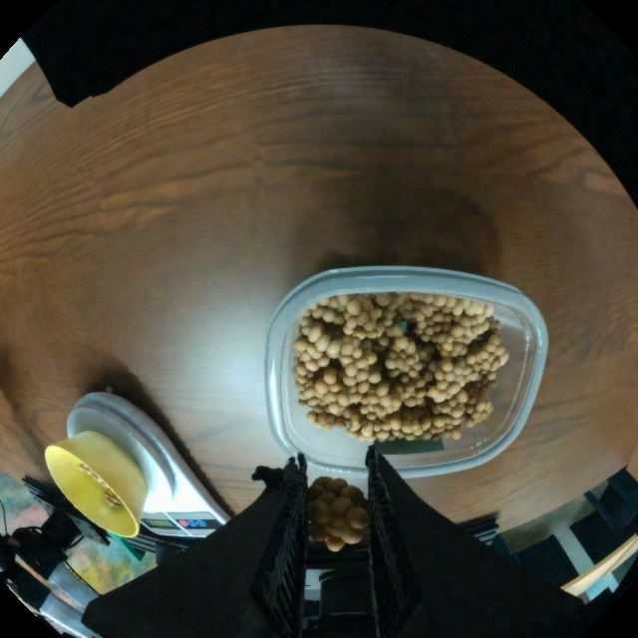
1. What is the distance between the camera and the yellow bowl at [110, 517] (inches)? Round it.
8 in
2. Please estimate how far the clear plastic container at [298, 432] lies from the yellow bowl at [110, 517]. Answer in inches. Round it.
10 in
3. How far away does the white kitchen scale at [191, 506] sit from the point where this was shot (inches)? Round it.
9 in
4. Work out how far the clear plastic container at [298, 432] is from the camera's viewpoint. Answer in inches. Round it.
6 in
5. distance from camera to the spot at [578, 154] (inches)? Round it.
6 in
